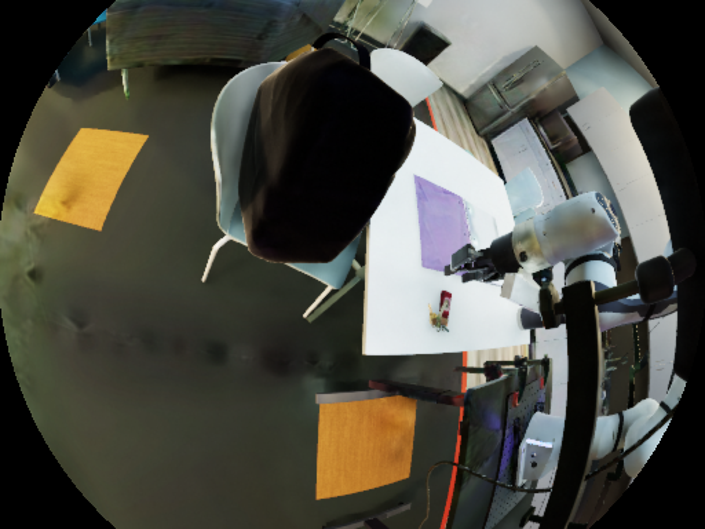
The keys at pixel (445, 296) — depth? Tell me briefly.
Estimated at 21.1 inches.

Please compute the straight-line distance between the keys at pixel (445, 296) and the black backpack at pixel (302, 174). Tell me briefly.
Approximately 16.0 inches.

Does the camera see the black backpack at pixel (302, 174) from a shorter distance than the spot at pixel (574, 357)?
No.

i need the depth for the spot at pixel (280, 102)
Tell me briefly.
14.0 inches.

